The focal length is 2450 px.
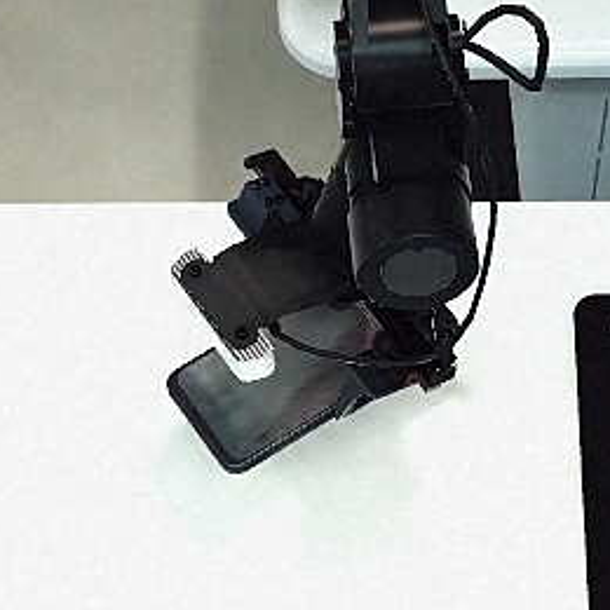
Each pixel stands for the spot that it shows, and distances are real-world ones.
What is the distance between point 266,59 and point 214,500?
113.9cm

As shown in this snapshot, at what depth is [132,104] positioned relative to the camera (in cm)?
248.1

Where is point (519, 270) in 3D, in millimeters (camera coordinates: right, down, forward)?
(131, -21, 1498)

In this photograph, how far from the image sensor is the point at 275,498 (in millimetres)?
1425

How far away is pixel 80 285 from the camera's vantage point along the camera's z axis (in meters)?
1.501

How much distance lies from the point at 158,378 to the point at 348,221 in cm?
27.1

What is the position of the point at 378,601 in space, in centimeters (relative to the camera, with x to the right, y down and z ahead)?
(4.2, 16.9, 139.0)

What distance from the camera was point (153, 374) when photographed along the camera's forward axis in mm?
1468

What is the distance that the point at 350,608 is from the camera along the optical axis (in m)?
1.389

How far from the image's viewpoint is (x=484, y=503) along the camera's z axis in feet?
4.658

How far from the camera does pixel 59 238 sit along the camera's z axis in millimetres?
1519

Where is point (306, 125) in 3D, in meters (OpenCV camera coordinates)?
(0.001, -0.180, 2.462)

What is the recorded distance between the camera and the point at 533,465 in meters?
1.431

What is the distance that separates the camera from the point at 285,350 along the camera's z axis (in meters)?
1.402

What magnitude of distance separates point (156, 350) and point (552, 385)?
0.784ft

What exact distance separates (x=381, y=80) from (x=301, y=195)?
0.522ft
